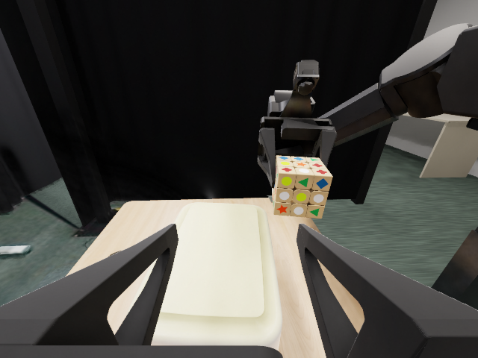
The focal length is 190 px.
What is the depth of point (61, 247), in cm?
132.3
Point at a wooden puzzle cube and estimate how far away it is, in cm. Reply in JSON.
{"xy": [302, 184], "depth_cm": 21.1}
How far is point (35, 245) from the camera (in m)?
1.336
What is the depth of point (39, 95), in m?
1.101
